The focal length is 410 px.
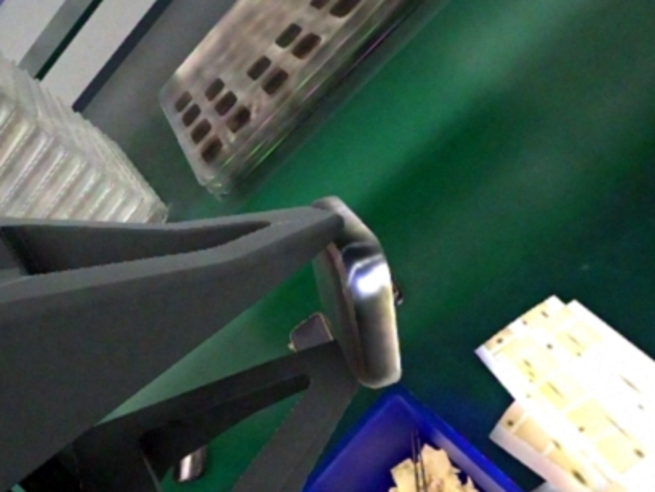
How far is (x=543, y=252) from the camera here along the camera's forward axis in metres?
0.289

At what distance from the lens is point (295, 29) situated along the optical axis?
22.07 inches

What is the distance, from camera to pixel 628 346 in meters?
0.230

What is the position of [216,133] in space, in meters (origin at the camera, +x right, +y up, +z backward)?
(-0.146, 0.131, -0.542)

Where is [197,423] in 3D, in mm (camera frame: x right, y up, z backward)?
(-35, -48, -99)

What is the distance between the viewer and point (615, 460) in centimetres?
20.3

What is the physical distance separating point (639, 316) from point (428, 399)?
124 millimetres

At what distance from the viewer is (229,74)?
2.010 ft

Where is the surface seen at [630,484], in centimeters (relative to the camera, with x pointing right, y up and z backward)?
(14.2, -11.7, -19.3)

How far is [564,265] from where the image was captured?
277 millimetres

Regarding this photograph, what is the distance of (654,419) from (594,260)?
9.8 centimetres

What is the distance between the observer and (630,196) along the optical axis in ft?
0.929

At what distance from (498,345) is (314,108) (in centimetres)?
36.7

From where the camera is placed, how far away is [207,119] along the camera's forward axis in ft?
1.901

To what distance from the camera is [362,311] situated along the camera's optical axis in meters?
0.081
